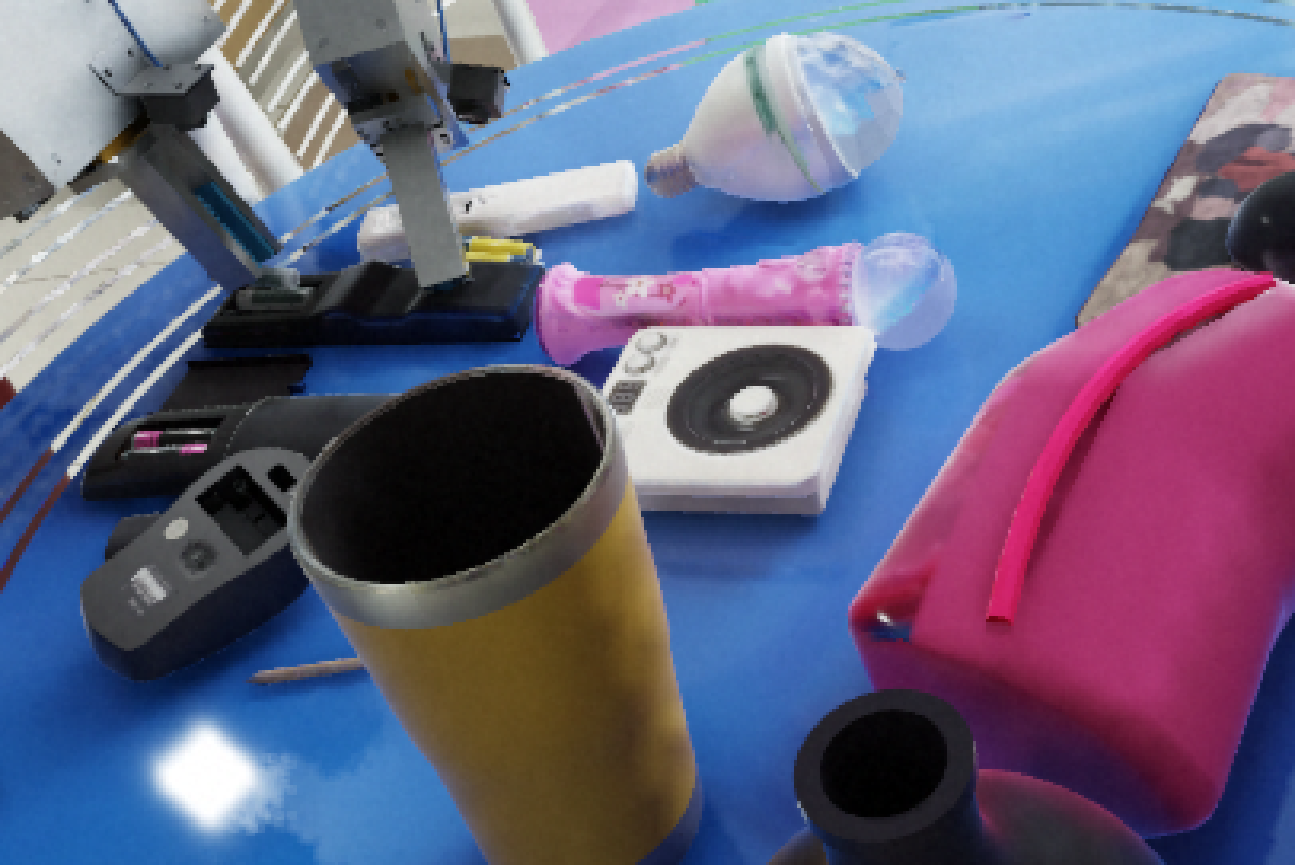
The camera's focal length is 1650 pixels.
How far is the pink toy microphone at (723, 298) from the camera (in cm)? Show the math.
Actual size ~ 19.0 cm
Edge pixels: (533, 306), (956, 289)
Apparent size = sqrt((956 - 533)**2 + (306 - 289)**2) = 423 px
Depth = focal length * actual size / apparent size = 1650 * 19.0 / 423 = 74.1 cm
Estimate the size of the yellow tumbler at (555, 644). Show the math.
Actual size ~ 17.1 cm
Edge pixels: (399, 395), (685, 851)
Apparent size = sqrt((685 - 399)**2 + (851 - 395)**2) = 538 px
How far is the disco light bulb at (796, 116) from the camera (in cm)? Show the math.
Actual size ~ 10.2 cm
Edge pixels: (695, 116), (902, 116)
Apparent size = 902 - 695 = 207 px
Depth = focal length * actual size / apparent size = 1650 * 10.2 / 207 = 81.3 cm
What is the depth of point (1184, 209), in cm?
76.6
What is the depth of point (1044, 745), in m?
0.46
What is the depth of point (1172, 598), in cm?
47.7
